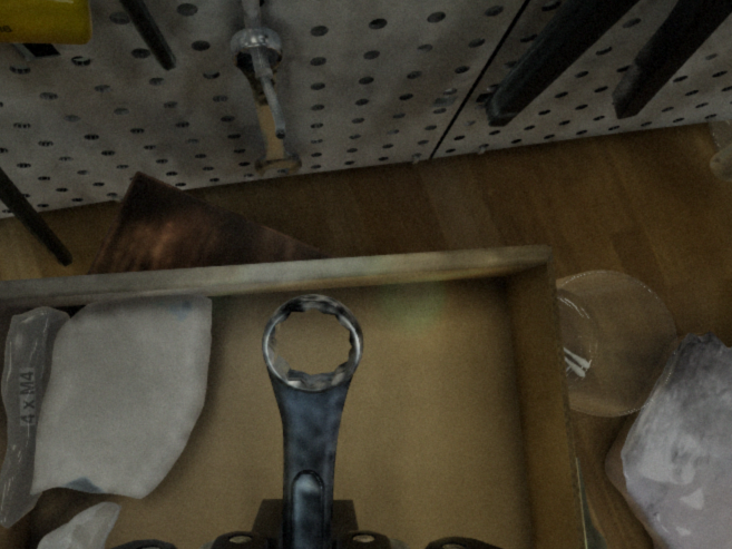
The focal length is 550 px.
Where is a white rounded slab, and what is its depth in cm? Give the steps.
Location: (126, 349)
Edges: (113, 493), (133, 297)
Apparent size = √((133 − 113)² + (493 − 297)²) = 197 px
Physical size ≈ 8.3 cm
Depth = focal length × physical size / apparent size = 550 × 8.3 / 197 = 23.2 cm
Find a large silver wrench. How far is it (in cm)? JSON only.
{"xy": [306, 501], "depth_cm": 14.1}
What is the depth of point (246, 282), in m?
0.217
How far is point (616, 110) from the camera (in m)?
0.289
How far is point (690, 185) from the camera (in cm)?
43.1
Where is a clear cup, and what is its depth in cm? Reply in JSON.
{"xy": [608, 311], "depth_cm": 38.1}
